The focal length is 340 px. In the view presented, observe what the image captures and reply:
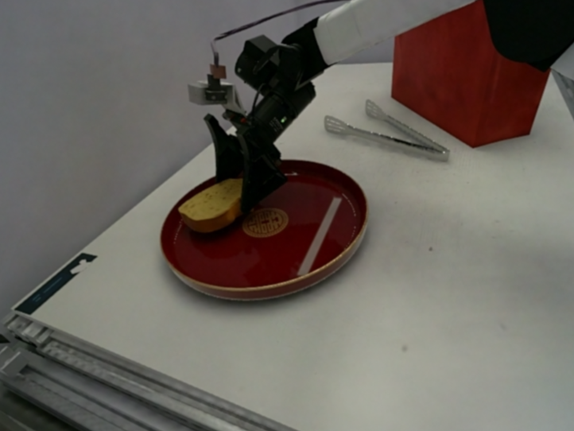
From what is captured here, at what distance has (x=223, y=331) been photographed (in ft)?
1.246

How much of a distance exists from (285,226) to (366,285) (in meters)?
0.151

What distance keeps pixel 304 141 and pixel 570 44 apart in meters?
0.490

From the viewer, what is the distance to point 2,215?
17.79 inches

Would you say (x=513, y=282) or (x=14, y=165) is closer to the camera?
(x=513, y=282)

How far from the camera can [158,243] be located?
0.521 metres

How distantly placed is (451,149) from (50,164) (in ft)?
2.160

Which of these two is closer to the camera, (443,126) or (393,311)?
(393,311)

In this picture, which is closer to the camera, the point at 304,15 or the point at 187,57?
the point at 187,57

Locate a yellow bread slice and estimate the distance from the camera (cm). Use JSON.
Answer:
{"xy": [225, 203], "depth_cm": 49.5}

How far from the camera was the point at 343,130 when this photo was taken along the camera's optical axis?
2.359ft

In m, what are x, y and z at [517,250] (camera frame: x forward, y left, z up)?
(0.415, -0.275, -0.042)

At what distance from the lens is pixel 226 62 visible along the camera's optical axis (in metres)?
0.856

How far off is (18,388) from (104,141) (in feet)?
1.218

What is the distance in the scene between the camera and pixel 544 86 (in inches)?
22.52

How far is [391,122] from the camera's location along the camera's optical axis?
0.721 metres

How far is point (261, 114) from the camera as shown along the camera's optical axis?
1.592 feet

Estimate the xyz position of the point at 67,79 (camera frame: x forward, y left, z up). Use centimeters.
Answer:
(50.3, 32.7, 20.3)
